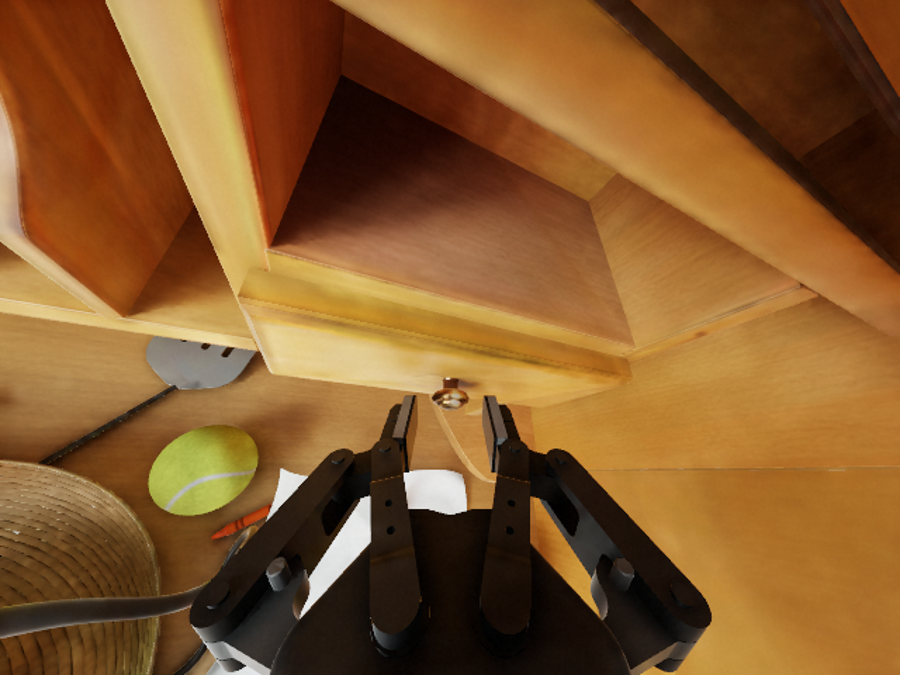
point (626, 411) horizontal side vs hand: right
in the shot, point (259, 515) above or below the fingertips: below
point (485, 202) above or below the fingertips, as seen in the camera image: above
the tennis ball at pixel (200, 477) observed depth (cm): 19.5
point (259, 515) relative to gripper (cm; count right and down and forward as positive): [-16.9, +13.6, +3.1]
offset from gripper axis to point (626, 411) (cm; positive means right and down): [+17.8, +7.1]
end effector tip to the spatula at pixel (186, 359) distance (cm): 27.9
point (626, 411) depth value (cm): 27.3
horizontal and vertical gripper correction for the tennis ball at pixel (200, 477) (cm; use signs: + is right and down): [-17.9, +6.5]
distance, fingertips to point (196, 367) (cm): 27.1
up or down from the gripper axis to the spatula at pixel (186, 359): down
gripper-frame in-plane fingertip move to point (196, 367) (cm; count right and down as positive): [-24.9, +2.7]
